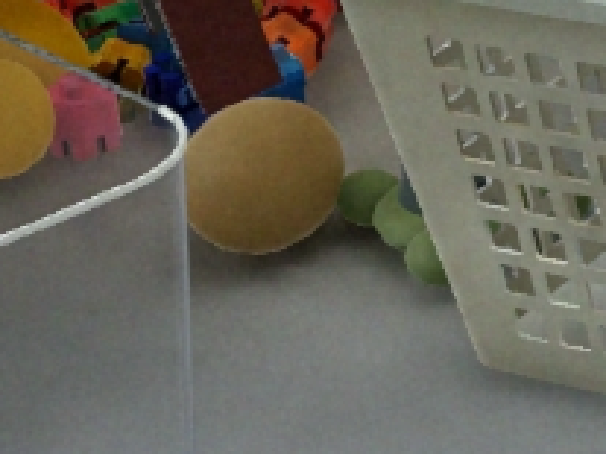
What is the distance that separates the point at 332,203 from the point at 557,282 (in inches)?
2.59

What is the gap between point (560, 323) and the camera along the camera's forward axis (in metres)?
0.925

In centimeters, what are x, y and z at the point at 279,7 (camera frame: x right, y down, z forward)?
(-0.6, -5.6, 107.2)

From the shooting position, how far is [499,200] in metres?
0.922

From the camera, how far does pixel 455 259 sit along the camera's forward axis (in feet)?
2.954

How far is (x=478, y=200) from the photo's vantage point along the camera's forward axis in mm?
886

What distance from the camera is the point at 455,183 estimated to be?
886mm

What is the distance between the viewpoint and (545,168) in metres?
0.866

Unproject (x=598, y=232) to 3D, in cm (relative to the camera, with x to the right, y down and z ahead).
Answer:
(6.1, 0.1, 86.9)

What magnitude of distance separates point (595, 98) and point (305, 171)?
136 millimetres

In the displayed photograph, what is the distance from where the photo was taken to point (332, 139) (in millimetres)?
979

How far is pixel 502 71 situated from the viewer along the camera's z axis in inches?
36.27

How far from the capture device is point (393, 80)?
878mm

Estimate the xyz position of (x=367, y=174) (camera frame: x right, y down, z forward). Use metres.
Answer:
(0.015, -0.012, 0.980)
